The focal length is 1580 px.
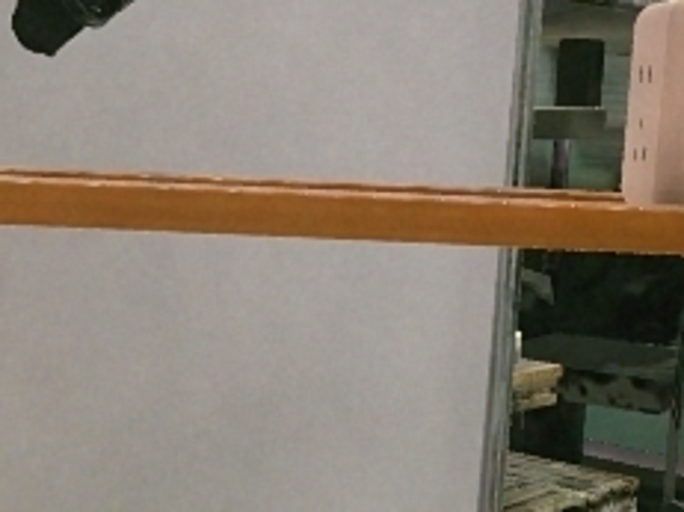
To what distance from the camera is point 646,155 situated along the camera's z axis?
43.0 centimetres

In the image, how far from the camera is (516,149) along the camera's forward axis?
1.029 metres

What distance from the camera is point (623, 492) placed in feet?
4.328

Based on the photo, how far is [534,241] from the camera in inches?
15.37
